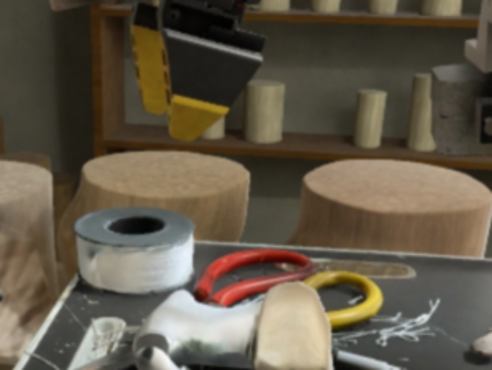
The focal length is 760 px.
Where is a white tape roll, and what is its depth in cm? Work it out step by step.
Pixel: (163, 235)
Edges: (78, 251), (192, 251)
Span in pixels = 192 − 78 = 114 px
Actual span ≈ 8.1 cm
Distance from the camera = focal length × actual span ÷ span in pixels = 760 × 8.1 ÷ 114 = 54.0 cm
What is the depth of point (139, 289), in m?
0.53
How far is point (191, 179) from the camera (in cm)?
119.0
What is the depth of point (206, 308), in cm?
42.3
